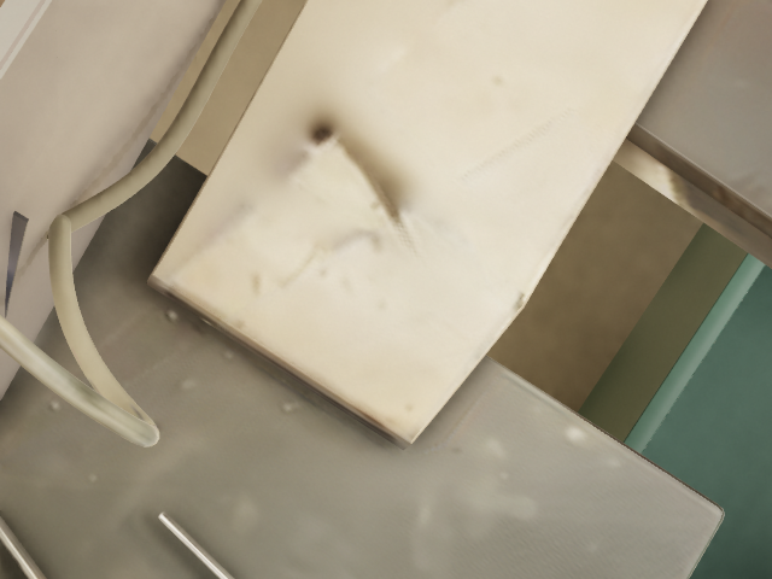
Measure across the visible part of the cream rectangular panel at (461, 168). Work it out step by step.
True size ~ 11.7 cm
Endpoints: (274, 56), (568, 233)
Size in the image = sqrt((568 - 274)**2 + (233 - 56)**2) = 343 px
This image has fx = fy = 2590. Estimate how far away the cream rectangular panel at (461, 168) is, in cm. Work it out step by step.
Distance from the camera = focal length * true size / size in the image = 2590 * 11.7 / 343 = 88.3 cm
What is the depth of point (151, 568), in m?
0.850
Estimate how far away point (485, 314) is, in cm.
87.5
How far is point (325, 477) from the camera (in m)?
0.867
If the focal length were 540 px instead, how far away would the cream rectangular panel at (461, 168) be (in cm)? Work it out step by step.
Distance from the camera = focal length * true size / size in the image = 540 * 11.7 / 343 = 18.4 cm
